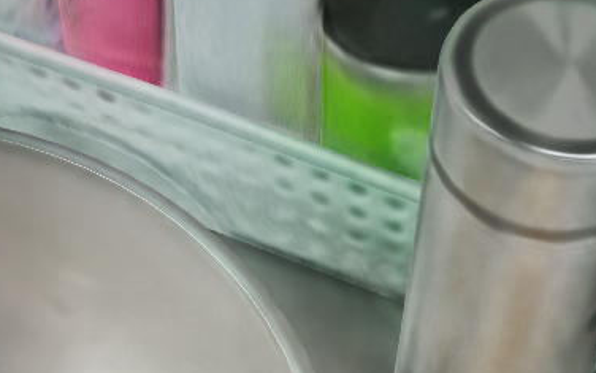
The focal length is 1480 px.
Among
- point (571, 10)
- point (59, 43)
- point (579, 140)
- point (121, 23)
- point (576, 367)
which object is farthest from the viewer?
point (59, 43)

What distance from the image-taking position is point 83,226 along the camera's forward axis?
506 mm

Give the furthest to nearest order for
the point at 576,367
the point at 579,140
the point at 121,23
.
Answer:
1. the point at 121,23
2. the point at 576,367
3. the point at 579,140

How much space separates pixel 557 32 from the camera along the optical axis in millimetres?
383

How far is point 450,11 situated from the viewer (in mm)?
537

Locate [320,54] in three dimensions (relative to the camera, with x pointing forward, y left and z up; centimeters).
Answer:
(56.7, -0.9, 5.0)

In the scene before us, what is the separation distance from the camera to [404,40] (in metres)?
0.527

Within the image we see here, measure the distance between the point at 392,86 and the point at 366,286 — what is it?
11.2cm

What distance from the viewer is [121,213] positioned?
1.618ft

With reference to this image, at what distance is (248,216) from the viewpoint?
60.8cm

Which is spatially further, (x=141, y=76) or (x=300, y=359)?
(x=141, y=76)

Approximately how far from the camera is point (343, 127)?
1.847 feet

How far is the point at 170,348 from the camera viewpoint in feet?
1.660

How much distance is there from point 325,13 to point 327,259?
0.115 metres

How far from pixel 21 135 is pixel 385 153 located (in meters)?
0.139

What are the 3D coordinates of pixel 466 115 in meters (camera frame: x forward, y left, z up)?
(0.365, -0.042, 0.018)

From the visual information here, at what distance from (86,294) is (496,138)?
0.207 meters

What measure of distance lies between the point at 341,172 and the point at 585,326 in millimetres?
151

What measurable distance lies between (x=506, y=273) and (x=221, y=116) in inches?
7.46

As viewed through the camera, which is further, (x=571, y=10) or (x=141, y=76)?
(x=141, y=76)

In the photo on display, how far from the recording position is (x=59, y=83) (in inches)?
23.19

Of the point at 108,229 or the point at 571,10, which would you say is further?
the point at 108,229

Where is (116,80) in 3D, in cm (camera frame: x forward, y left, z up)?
(56.7, 6.9, 4.0)
